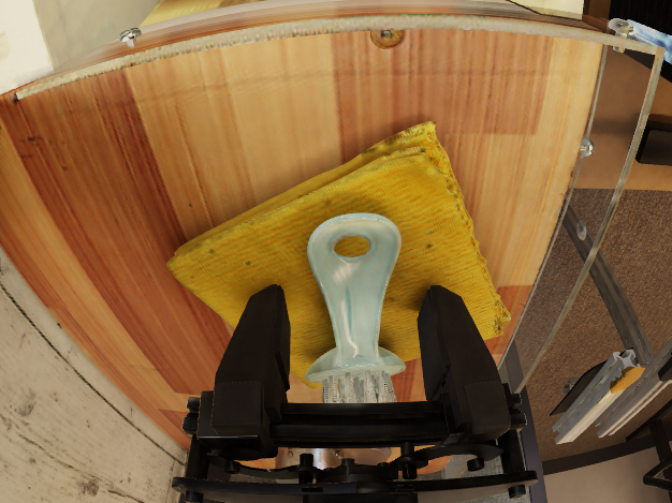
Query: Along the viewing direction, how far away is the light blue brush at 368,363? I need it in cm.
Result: Roughly 13.8 cm
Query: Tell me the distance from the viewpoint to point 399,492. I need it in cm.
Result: Roughly 8.2 cm
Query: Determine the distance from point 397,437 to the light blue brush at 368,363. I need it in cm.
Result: Roughly 4.1 cm
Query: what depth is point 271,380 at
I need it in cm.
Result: Roughly 10.2 cm
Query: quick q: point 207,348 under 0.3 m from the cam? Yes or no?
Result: Yes
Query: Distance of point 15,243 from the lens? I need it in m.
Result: Roughly 0.142 m
